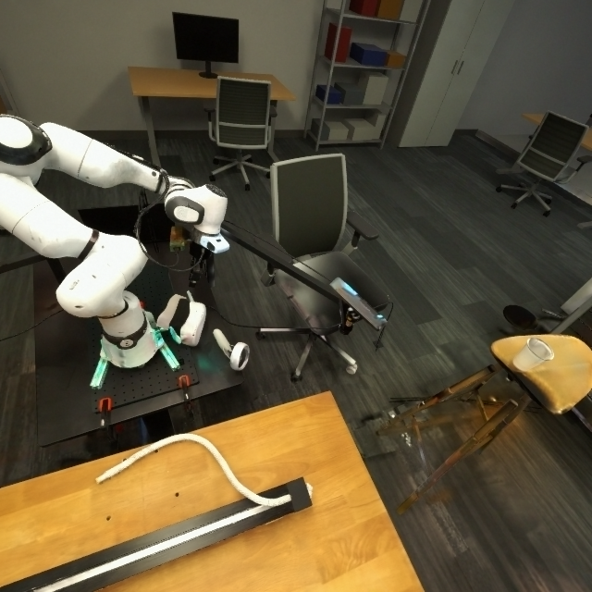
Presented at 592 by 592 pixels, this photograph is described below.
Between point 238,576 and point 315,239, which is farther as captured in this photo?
point 315,239

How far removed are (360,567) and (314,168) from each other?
4.969 ft

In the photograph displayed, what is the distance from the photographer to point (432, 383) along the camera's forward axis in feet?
6.833

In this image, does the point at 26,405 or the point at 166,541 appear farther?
the point at 26,405

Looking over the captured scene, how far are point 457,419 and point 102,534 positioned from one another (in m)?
1.820

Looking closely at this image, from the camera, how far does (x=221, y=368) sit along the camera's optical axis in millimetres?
1137

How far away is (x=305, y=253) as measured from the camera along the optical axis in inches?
75.68

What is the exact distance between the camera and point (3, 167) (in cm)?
72.1

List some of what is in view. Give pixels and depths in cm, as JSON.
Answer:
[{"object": "cup", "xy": [529, 357], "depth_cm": 125.3}, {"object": "white rope", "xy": [108, 473], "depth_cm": 86.5}, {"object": "black slotted rail", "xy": [187, 537], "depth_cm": 77.1}, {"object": "controller", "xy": [224, 344], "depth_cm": 115.6}, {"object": "headset", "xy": [186, 327], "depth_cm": 111.0}, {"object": "stool", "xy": [550, 381], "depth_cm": 130.1}]

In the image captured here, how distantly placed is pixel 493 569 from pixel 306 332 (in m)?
1.395

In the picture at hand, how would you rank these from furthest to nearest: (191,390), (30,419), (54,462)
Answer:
(30,419) > (54,462) > (191,390)

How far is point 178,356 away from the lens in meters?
1.131

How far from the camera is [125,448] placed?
1.587 m

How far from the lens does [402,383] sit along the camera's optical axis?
2.052 meters

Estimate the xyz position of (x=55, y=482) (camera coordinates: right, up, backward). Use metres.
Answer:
(-0.615, -0.477, -0.848)

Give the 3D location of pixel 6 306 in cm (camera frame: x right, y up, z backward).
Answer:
(-177.9, -6.5, -203.1)

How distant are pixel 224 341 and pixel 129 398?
0.334 m

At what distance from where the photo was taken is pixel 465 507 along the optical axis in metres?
1.618
